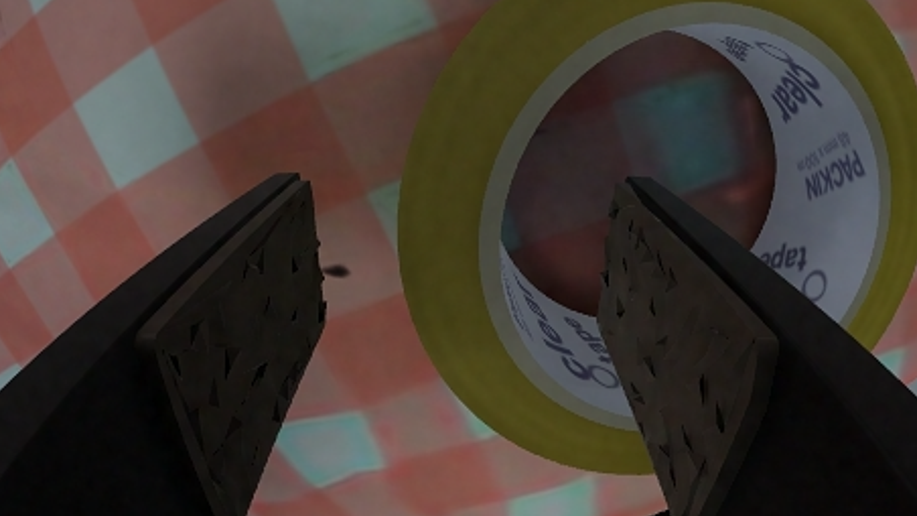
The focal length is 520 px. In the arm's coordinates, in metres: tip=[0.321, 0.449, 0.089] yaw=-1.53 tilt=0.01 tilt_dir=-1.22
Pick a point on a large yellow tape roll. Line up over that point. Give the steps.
Large yellow tape roll: at (875, 216)
Spot straight below the gripper: (461, 245)
Gap right in the picture: about 0.081 m
Gap up in the picture: about 0.008 m
Picture right, in the arm's axes = (cos(yaw), sin(yaw)) = (cos(-1.53), sin(-1.53)) = (0.041, -0.999)
Picture up, in the arm's axes = (-sin(yaw), cos(yaw)) = (0.999, 0.041)
Move = gap right * picture right + gap up * picture up = 0.081 * (0.041, -0.999) + 0.008 * (0.999, 0.041) = (0.011, -0.081) m
Target = tip + move = (0.321, 0.449) + (0.011, -0.081) = (0.332, 0.368) m
Distance to move = sqrt(0.011^2 + (-0.081)^2) = 0.082 m
Lined up before the move (within 0.02 m)? 0.082 >= 0.02, so no
